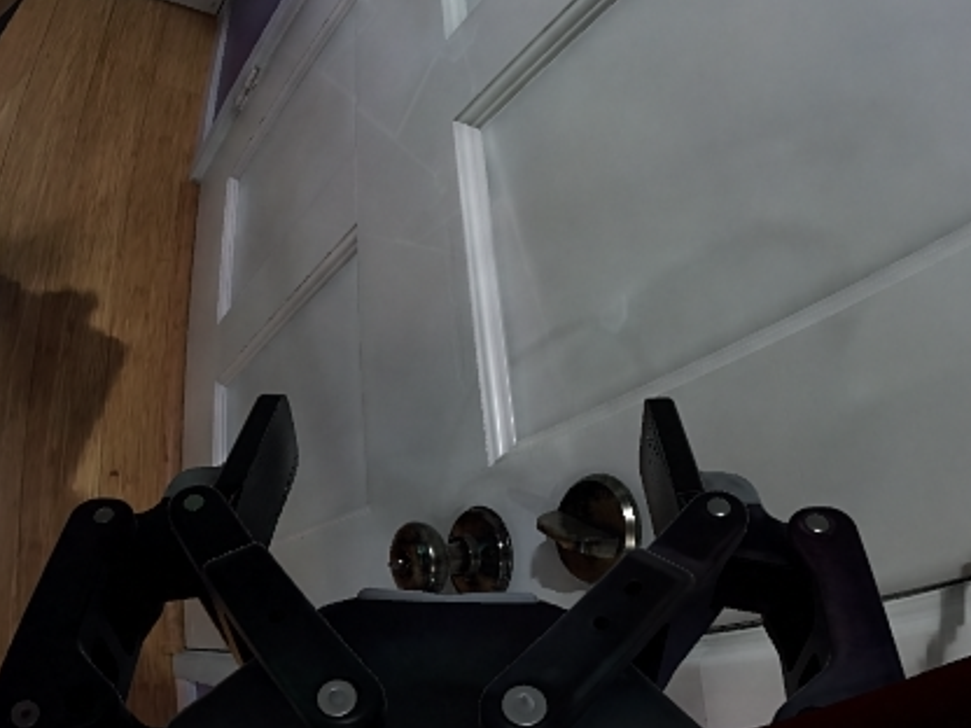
How far must the arm move sideways so the gripper is aligned with the spot at pixel (710, 654)? Roughly is fine.
right 10 cm
Quick check: fingertips to the spot at pixel (472, 99), along the approach axis, how far? Roughly is fine.
43 cm
Need depth of the spot at pixel (710, 654) from the camera. Roughly is fine.
30 cm
